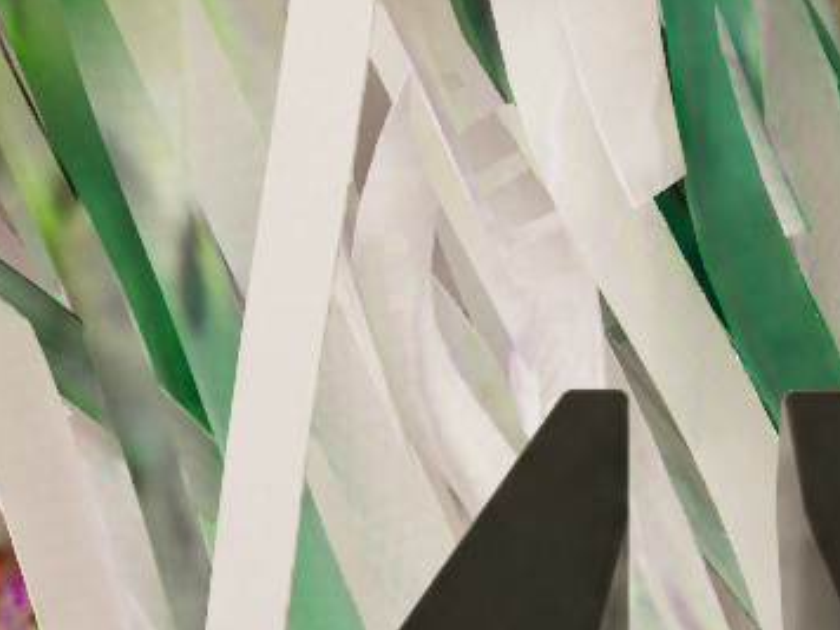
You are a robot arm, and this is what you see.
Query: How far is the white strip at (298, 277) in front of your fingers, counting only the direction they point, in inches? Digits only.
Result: 2.2
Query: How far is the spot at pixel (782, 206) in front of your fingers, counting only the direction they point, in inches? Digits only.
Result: 2.8
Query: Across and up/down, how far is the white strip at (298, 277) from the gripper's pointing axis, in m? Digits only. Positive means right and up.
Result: (-0.038, -0.025)
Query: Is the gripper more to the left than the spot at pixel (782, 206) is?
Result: yes
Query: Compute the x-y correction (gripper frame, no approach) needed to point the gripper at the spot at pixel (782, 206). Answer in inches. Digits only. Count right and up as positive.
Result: (0.5, -1.0)
